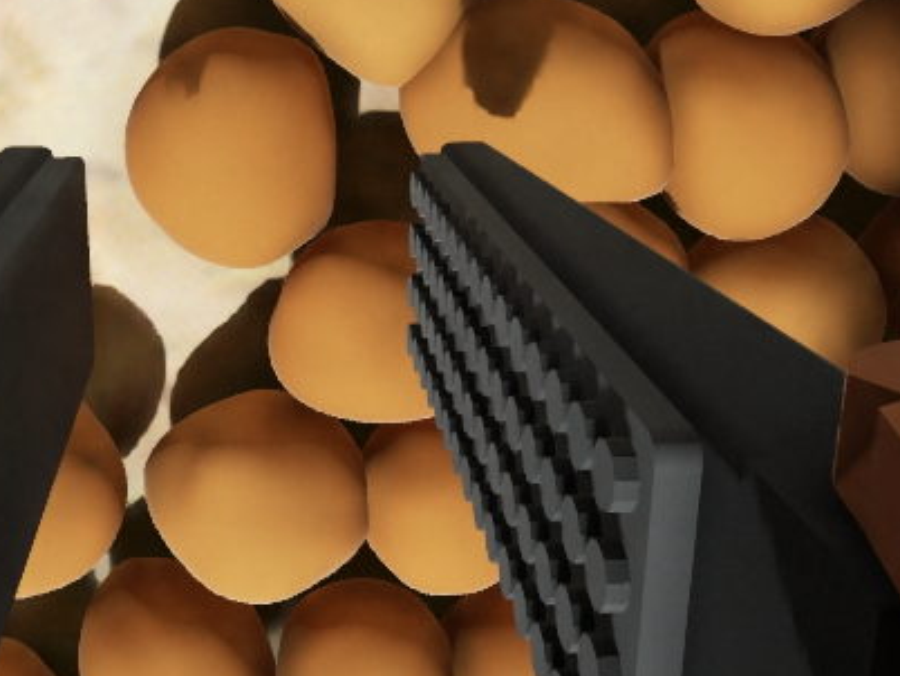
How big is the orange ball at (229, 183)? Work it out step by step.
Actual span: about 3.0 cm
Opposite edges: (229, 27), (229, 268)
Apparent span = 268 - 27 = 241 px
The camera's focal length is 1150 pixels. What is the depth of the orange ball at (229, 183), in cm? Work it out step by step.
Depth = focal length * actual span / apparent span = 1150 * 3.0 / 241 = 14.3 cm
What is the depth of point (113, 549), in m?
0.177
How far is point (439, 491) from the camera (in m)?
0.150
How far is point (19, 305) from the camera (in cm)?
7.4
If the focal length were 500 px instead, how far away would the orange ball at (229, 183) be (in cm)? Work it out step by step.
Depth = focal length * actual span / apparent span = 500 * 3.0 / 241 = 6.2 cm
